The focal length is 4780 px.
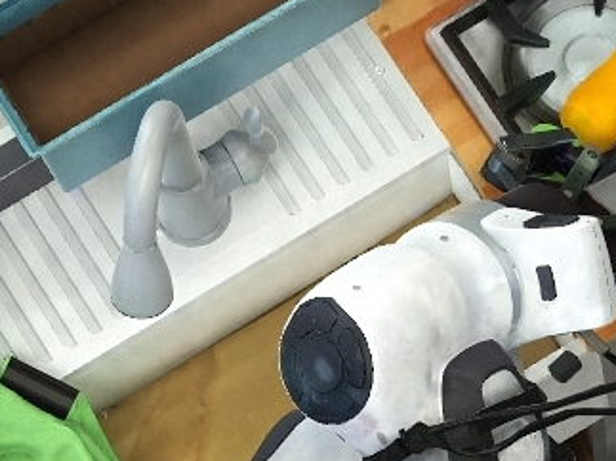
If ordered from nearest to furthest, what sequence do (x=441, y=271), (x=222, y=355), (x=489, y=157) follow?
(x=441, y=271) < (x=489, y=157) < (x=222, y=355)

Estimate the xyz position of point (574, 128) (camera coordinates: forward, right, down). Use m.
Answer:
(2.958, 0.165, -0.063)

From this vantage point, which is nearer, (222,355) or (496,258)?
(496,258)

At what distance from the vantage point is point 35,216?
9.947 feet

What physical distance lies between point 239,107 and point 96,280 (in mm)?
145

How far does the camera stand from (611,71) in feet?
9.712

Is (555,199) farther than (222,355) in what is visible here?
No

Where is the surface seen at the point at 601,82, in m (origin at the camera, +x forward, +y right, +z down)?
(2.957, 0.181, -0.091)

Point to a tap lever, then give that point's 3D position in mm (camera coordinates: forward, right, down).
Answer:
(248, 151), at (2970, -37, -49)

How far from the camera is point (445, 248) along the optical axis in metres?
2.744

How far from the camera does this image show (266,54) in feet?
9.709

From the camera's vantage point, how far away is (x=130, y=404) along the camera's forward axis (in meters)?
3.094

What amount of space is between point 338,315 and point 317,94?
394mm

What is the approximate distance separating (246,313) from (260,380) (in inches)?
1.74

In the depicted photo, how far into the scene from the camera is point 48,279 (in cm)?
301.7

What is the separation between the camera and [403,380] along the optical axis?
2.679 metres

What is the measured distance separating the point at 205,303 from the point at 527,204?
0.976 ft

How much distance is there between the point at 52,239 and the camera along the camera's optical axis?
3.026 metres
